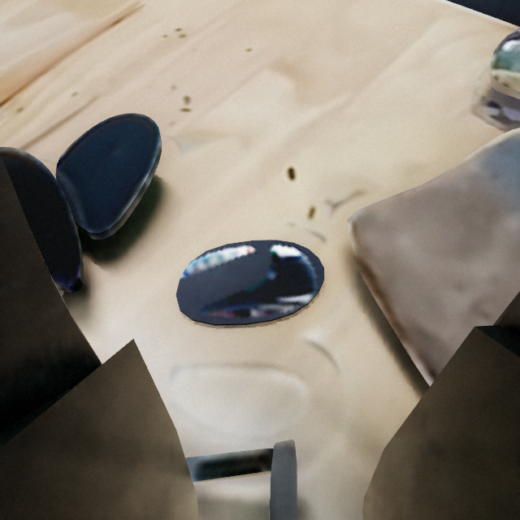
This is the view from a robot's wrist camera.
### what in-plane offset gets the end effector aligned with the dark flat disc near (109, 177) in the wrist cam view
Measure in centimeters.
Left by 4.7 cm, up by 5.9 cm

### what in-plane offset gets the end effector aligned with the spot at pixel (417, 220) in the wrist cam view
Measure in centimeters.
Right by 4.0 cm, up by 4.7 cm

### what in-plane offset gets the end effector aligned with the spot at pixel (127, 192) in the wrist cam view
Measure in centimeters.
Left by 4.0 cm, up by 5.5 cm

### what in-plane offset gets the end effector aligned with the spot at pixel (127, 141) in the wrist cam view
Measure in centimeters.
Left by 4.3 cm, up by 7.1 cm

